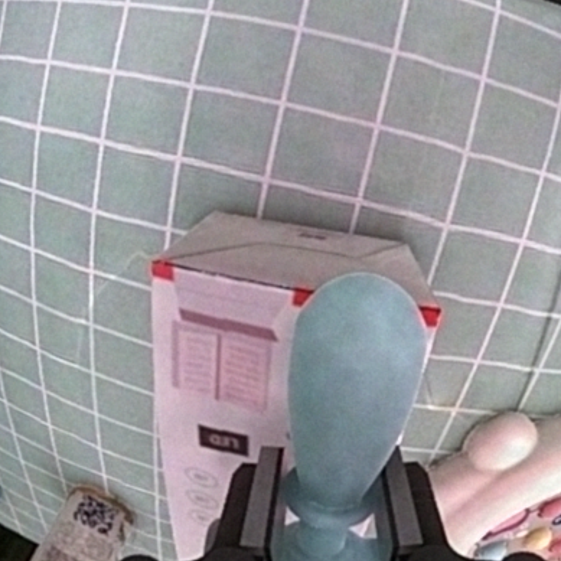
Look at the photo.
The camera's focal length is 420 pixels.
From the viewpoint of this photo, the point at (195, 254) is 0.149m away.
For the point at (230, 114) versus the light blue handled toy located at (351, 345), closer to the camera is the light blue handled toy located at (351, 345).
The z-distance from the camera to the point at (144, 186) is 0.212m.
The distance from the camera to the point at (325, 3) is 0.166m.
Along the camera's viewing axis, the point at (341, 375) is 0.078m out.
In this image, the depth of the point at (247, 193) is roughly 0.206m.
The range from the camera to the point at (170, 303) is 0.142m.
The distance from the light blue handled toy located at (351, 345) to the point at (325, 3) is 0.168m.
